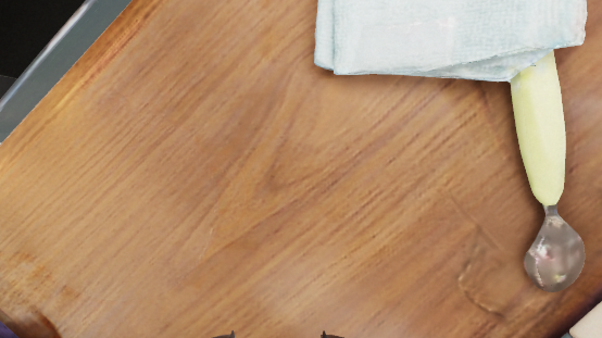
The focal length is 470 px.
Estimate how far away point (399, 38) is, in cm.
23.8
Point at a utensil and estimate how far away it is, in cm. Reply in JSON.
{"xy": [535, 89], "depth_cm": 23.8}
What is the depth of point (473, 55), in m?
0.23
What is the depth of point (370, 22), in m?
0.24
